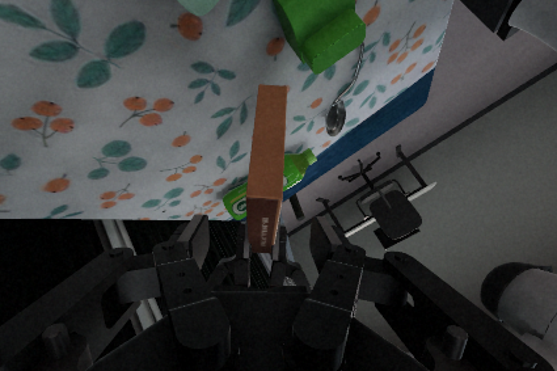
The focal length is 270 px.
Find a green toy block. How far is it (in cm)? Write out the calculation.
Position in the image: (330, 13)
Edges: (283, 30), (355, 6)
Apparent size = √((355 - 283)² + (30 - 6)²) = 76 px
True size ≈ 6.9 cm
Distance = focal length × true size / apparent size = 270 × 6.9 / 76 = 24.5 cm
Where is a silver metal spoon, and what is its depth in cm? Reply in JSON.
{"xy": [338, 112], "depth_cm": 48.2}
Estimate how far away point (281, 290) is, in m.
0.090
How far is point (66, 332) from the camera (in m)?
0.071
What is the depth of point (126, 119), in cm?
29.0
